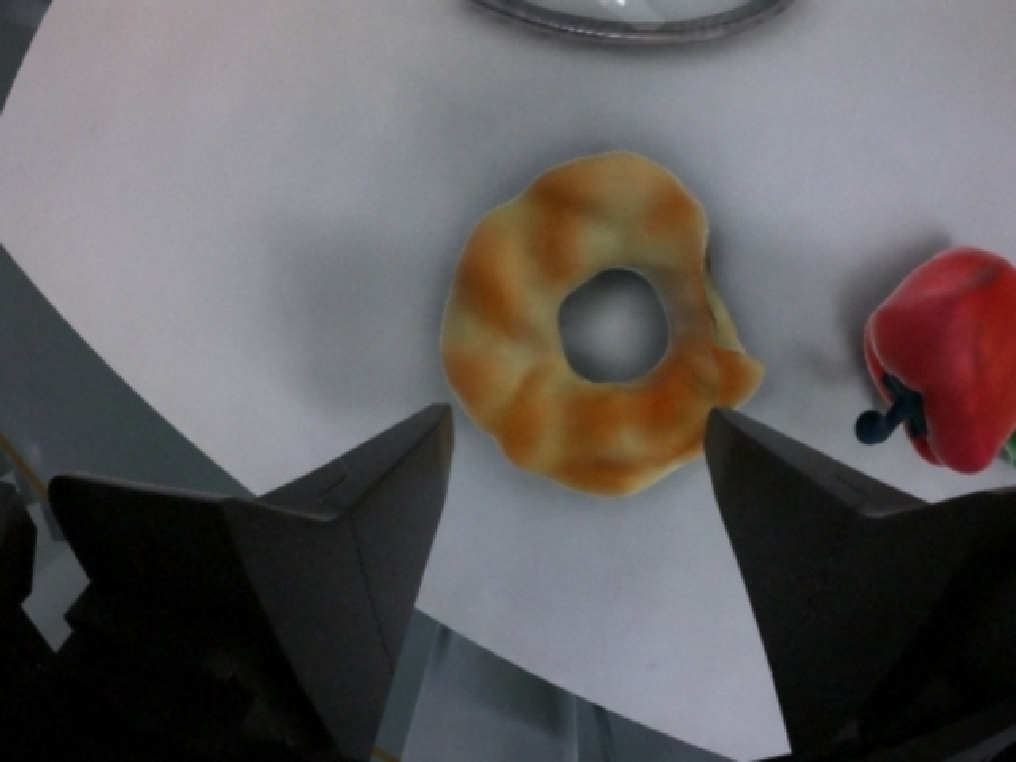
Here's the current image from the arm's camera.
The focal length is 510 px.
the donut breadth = 89 millimeters
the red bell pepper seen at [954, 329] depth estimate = 103 millimeters
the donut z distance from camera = 134 millimeters
